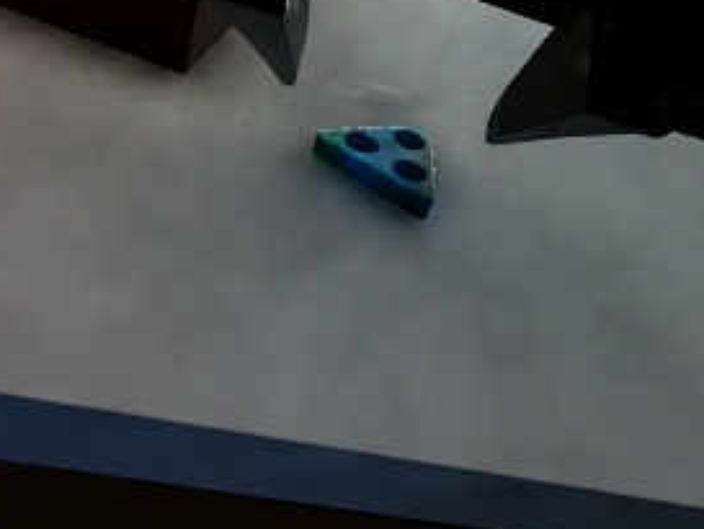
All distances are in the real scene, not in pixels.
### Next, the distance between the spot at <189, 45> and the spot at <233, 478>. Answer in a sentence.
The spot at <189, 45> and the spot at <233, 478> are 160 mm apart.

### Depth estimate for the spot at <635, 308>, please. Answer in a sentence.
Looking through the camera, the spot at <635, 308> is about 282 mm away.

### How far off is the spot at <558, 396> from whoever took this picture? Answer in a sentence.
From the viewpoint of this photo, the spot at <558, 396> is 241 mm away.

